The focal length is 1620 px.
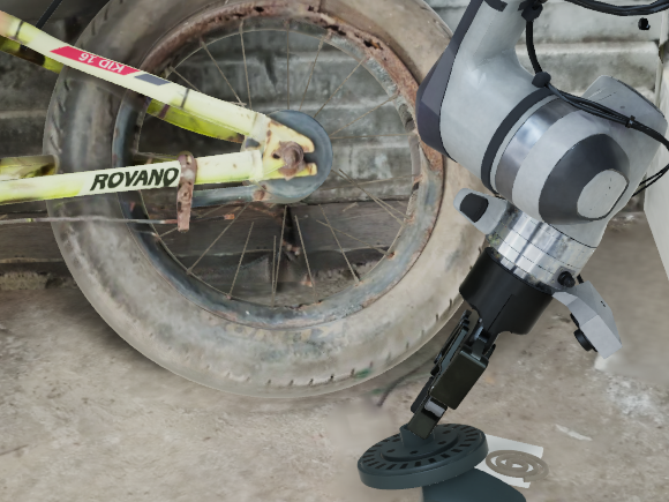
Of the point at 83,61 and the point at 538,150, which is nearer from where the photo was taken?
the point at 538,150

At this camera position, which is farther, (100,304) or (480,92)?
(100,304)

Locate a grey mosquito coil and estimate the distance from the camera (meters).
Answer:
(523, 458), 1.493 meters

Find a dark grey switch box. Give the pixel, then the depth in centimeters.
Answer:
(474,499), 141.7 centimeters

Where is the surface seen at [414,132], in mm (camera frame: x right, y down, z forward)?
(81, -120, 1642)

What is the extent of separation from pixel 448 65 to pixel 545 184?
0.132 m

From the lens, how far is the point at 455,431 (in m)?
1.489

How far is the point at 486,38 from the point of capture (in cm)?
130.8

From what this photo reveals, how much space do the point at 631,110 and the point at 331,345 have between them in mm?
391

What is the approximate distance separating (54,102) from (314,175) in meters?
0.260

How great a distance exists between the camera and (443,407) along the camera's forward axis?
1.426 meters

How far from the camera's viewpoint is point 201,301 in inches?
61.60

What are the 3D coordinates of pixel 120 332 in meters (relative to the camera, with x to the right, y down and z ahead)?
(-0.206, 0.079, 1.554)

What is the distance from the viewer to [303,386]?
1.569 meters

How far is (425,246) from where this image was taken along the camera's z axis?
1.615 meters

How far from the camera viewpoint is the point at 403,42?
1629mm

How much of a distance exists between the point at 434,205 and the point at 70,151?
1.198 feet

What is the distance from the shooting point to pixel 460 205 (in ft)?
4.777

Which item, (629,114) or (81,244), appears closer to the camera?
(629,114)
